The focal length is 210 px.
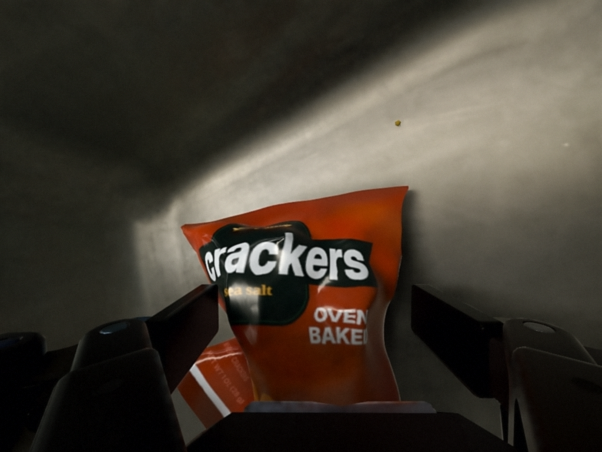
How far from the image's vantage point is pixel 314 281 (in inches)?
3.53

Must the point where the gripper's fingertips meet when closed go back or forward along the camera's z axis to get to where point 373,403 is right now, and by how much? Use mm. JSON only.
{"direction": "back", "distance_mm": 74}

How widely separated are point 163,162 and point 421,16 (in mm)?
199

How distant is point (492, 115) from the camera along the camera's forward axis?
0.338ft

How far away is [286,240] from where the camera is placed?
0.297 ft

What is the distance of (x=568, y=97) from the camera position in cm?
9.1

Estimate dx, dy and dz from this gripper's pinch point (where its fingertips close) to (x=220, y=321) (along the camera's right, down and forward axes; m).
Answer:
(-0.070, 0.040, 0.062)

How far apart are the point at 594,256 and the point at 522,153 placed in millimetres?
50

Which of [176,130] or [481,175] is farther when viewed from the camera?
[176,130]

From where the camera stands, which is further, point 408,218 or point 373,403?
point 408,218

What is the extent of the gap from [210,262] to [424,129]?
129 millimetres

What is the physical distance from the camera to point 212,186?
0.591ft

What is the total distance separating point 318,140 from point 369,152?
1.37 inches

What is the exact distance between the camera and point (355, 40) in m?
0.119

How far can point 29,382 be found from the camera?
0.135 ft

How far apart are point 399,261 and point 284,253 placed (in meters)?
0.054

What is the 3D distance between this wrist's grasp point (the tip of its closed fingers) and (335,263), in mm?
26

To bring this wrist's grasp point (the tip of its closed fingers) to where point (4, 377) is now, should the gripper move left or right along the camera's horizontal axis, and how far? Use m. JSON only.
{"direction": "left", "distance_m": 0.061}

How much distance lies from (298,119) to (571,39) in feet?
0.420

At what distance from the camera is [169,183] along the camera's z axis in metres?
0.194

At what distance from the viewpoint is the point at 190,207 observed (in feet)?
0.627

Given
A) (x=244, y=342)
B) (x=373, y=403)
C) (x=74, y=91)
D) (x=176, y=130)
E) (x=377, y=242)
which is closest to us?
(x=373, y=403)

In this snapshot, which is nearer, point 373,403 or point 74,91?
point 373,403

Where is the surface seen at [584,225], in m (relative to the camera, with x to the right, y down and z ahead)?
(0.116, 0.000, 0.088)

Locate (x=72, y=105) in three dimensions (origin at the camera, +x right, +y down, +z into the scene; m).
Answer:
(-0.136, -0.071, 0.127)

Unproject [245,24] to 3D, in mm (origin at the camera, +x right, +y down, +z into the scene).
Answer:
(-28, -102, 108)

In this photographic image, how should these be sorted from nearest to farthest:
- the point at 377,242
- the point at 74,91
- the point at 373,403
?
the point at 373,403 < the point at 377,242 < the point at 74,91
